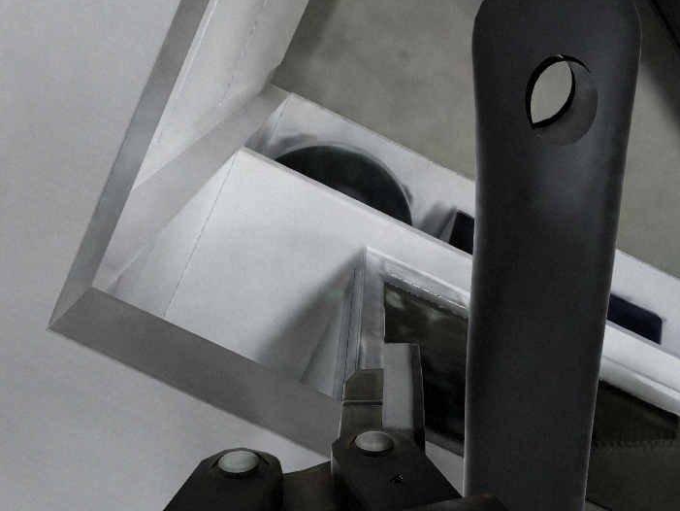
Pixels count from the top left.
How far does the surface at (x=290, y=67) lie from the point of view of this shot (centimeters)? The depth is 113.3 centimeters.
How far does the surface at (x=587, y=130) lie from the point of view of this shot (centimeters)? The depth is 14.0 centimeters.
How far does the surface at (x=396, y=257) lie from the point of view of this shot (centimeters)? The depth is 67.2 centimeters.
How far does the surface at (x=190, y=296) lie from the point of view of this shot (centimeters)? The depth is 69.0 centimeters.
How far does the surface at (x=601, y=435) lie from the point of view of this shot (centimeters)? The depth is 51.1 centimeters.
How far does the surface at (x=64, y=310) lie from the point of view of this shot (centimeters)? The depth is 26.0 centimeters.
